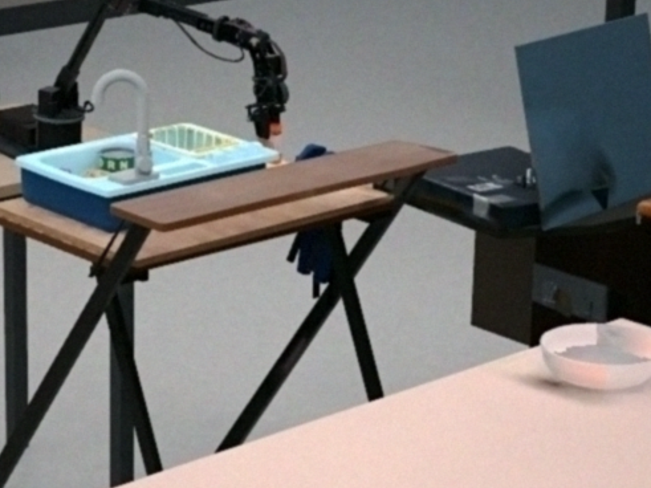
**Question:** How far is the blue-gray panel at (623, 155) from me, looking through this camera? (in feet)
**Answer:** Approximately 14.8 feet.

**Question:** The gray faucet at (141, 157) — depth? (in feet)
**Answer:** Approximately 12.9 feet.

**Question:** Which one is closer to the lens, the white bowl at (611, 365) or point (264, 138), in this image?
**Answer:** The white bowl at (611, 365).

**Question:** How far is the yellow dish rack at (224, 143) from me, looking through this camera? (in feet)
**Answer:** Approximately 13.7 feet.

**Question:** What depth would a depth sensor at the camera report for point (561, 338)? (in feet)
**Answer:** Approximately 11.4 feet.

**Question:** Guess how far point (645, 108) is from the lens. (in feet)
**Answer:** Approximately 15.0 feet.

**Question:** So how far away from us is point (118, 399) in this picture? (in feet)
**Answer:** Approximately 15.4 feet.

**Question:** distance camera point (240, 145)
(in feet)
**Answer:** Approximately 13.4 feet.

